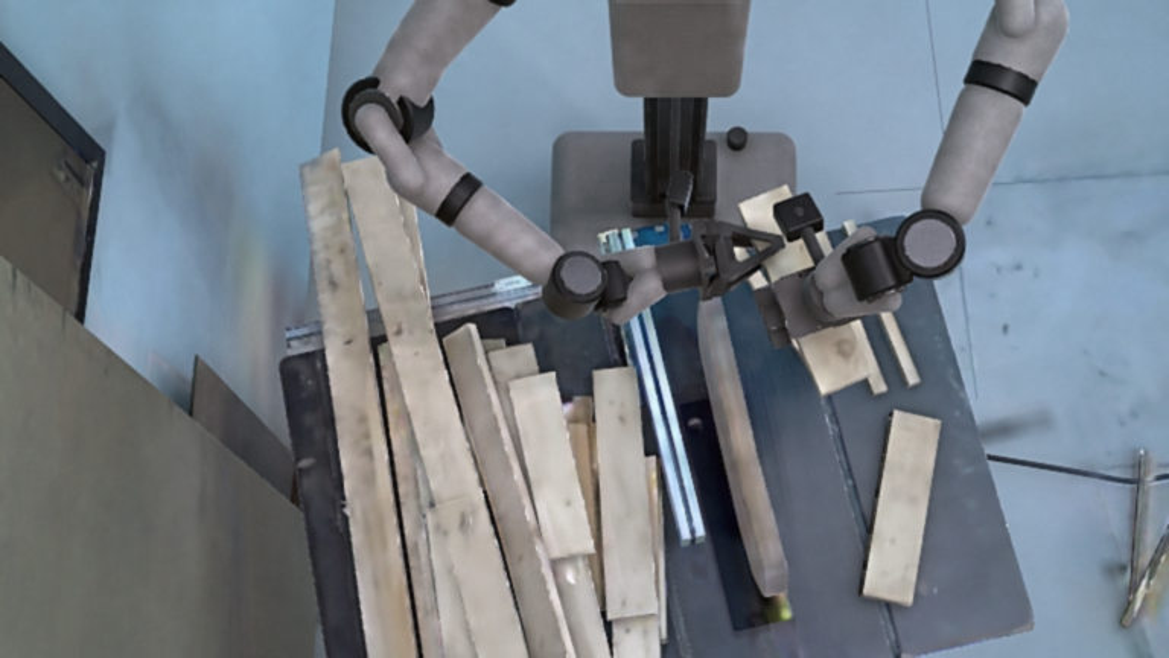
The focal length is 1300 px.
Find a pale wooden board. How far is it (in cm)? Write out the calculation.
Position in the image: (907, 506)
Edge pixels: (886, 601), (917, 414)
Apparent size = √((917 - 886)² + (601 - 414)²) = 190 px
Actual size ≈ 24.4 cm
Depth = focal length · actual size / apparent size = 1300 · 24.4 / 190 = 166.9 cm
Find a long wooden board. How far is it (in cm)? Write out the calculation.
Position in the image: (370, 552)
Edge pixels: (333, 409), (380, 402)
Apparent size = √((380 - 333)² + (409 - 402)²) = 48 px
Actual size ≈ 6.3 cm
Depth = focal length · actual size / apparent size = 1300 · 6.3 / 48 = 170.6 cm
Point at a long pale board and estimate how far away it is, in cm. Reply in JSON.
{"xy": [446, 521], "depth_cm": 166.0}
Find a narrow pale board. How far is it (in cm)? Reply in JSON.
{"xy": [463, 363], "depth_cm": 173.2}
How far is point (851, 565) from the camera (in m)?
1.667
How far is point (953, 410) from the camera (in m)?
1.721
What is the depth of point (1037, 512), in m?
2.447
